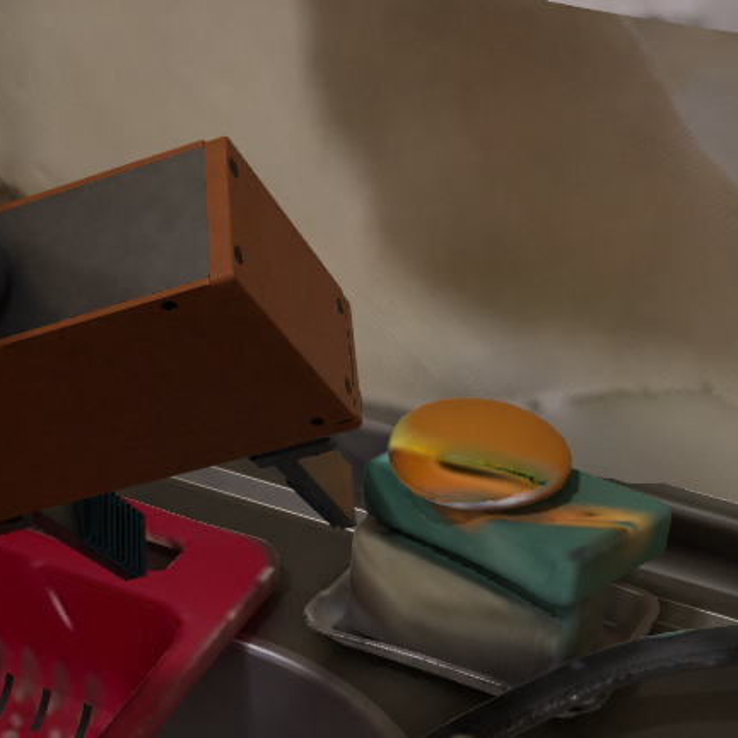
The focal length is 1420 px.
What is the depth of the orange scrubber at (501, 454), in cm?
59.7
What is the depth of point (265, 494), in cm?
74.0
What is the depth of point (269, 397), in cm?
38.4
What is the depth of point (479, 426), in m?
0.60
